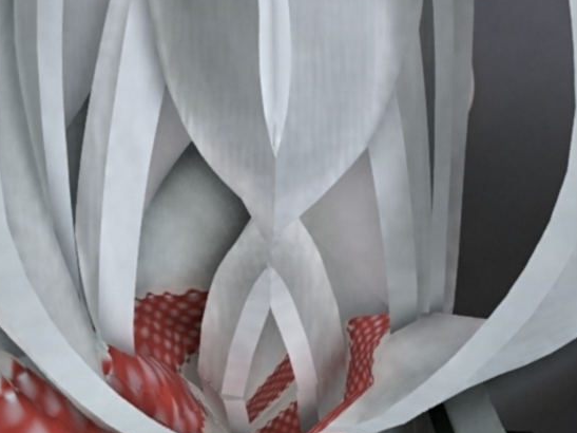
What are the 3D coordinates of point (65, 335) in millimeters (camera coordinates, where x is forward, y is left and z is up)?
(58, 19, -10)

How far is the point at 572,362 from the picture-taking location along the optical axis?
235 millimetres

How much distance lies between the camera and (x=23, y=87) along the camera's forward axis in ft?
0.194

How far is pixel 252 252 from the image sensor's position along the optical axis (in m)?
0.062

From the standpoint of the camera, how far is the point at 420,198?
0.228 ft

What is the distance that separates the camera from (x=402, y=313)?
0.074 metres

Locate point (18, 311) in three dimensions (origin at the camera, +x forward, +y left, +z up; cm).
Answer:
(4.4, 1.7, -0.6)

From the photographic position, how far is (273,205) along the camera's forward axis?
0.176 feet

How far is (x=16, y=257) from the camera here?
0.042 meters

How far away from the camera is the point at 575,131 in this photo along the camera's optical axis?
4.5 cm

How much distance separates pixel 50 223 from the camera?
63mm
